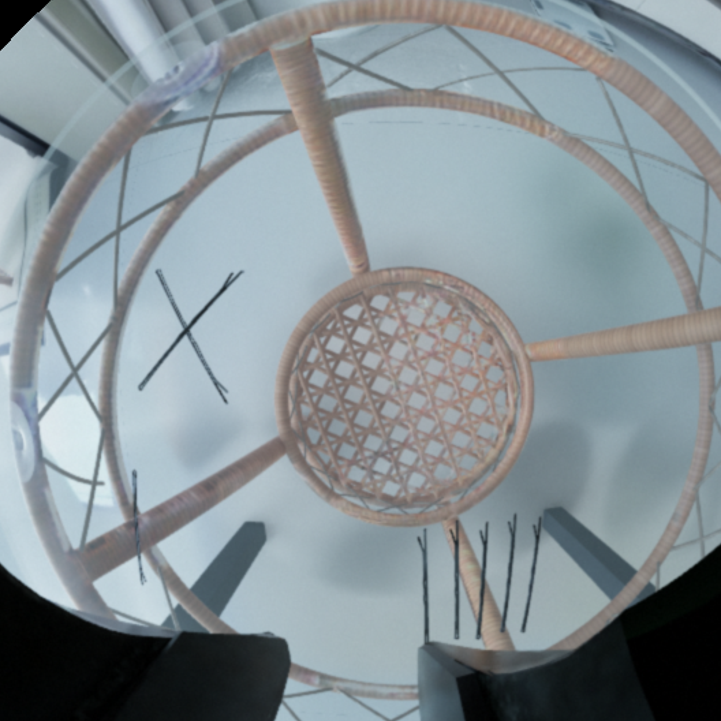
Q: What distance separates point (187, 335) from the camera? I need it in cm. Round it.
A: 11 centimeters
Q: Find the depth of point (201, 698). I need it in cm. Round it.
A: 3 centimeters
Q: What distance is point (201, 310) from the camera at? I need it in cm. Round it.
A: 11 centimeters
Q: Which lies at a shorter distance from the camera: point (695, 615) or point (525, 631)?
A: point (695, 615)
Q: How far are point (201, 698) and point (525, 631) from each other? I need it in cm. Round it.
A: 13 centimeters
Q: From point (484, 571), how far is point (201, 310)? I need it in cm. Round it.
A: 13 centimeters
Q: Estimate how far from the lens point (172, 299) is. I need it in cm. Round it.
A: 11 centimeters
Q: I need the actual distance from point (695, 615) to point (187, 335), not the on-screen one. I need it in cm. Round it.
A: 14 centimeters
